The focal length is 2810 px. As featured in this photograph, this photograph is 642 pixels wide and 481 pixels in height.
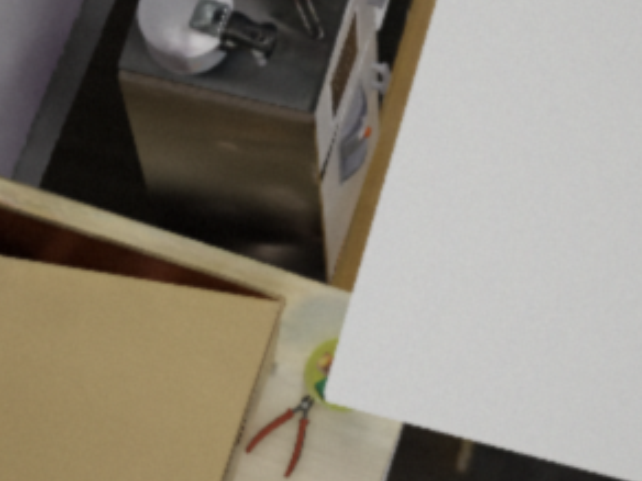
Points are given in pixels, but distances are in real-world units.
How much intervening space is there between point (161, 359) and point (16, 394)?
8.44 inches

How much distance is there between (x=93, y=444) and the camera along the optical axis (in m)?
4.003

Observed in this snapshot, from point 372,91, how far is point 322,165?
1.133 ft

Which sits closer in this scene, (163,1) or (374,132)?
(163,1)

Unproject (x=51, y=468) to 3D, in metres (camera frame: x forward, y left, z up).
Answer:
(3.993, 0.383, -0.325)

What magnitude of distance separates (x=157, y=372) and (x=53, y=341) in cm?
15.8

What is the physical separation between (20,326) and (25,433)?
0.161 m

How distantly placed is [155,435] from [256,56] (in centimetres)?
57.1

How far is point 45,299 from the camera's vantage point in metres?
4.073

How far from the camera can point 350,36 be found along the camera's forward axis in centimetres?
407.5

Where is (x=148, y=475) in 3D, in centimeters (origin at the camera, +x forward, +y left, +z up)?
(398.6, 24.5, -33.4)

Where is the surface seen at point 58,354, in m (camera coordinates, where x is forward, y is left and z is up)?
(4.046, 0.379, -0.165)

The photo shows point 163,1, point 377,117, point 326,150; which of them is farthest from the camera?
point 377,117

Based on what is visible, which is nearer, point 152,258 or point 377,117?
point 152,258

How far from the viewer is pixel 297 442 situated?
4.322 meters

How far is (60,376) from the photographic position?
13.241 feet

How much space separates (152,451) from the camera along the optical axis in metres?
3.997

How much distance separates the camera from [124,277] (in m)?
4.080

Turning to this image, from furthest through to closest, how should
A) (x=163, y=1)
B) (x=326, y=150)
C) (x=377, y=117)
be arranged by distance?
(x=377, y=117) → (x=326, y=150) → (x=163, y=1)

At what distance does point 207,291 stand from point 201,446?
0.763 feet

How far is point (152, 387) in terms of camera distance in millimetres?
4027

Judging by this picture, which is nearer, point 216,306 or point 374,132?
point 216,306

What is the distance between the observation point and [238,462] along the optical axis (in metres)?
4.293
